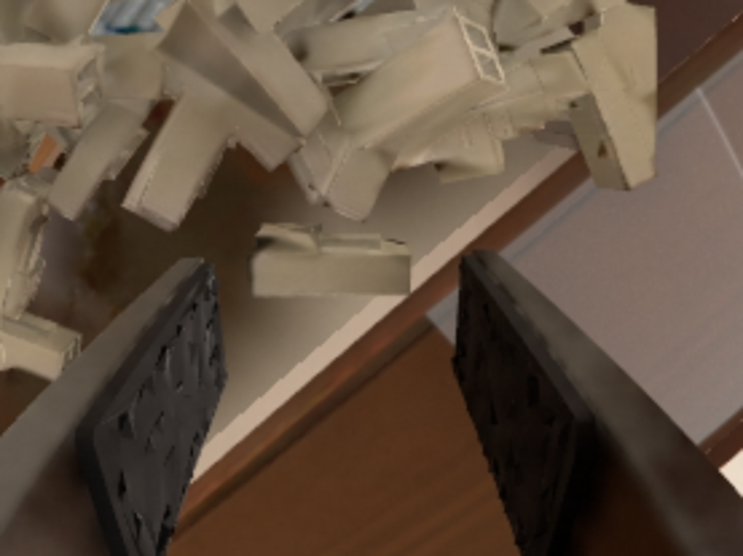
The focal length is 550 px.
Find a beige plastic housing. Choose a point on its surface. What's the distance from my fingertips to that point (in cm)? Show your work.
Where the fingertips would meet: pixel (338, 318), depth ≈ 9.4 cm
Beige plastic housing: pixel (282, 272), depth ≈ 9.3 cm
Ahead = object depth - fingertip depth = 9.3 - 9.4 = -0.1 cm
Right of the fingertips ≈ -1.0 cm
Down from the fingertips ≈ -0.8 cm
Straight-line distance = √(ahead² + right² + down²) = √((-0.1)² + (-1.0)² + (-0.8)²) = 1.3 cm
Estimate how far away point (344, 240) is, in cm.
9.4
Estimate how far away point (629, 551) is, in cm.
3.7
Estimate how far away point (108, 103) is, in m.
0.08
